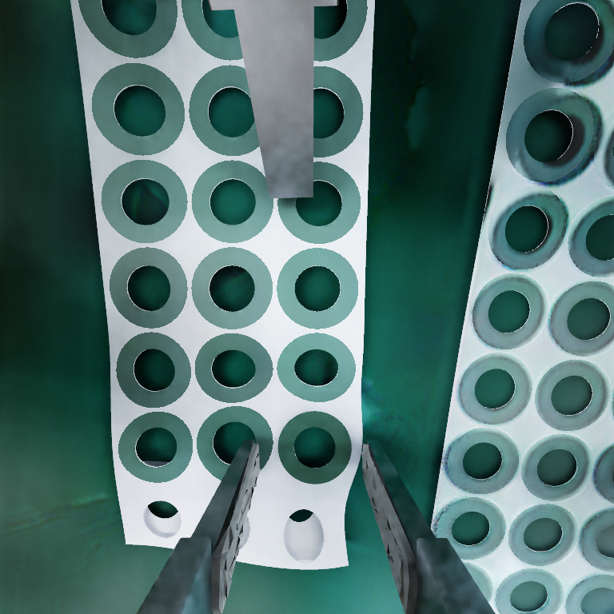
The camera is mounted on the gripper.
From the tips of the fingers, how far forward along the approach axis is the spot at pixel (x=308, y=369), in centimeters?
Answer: 0.6cm
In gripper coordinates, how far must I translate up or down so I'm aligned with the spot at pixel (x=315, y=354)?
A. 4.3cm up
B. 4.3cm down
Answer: A. 4.3cm up
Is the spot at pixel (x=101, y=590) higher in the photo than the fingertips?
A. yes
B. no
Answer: B. no
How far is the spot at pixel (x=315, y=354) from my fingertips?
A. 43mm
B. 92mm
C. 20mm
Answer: A. 43mm
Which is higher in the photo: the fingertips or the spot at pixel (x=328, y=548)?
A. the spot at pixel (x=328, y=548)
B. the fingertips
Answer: B. the fingertips
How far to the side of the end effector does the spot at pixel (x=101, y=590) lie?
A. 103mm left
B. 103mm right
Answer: A. 103mm left
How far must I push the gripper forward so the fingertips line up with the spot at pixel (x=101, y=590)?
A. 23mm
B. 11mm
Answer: B. 11mm
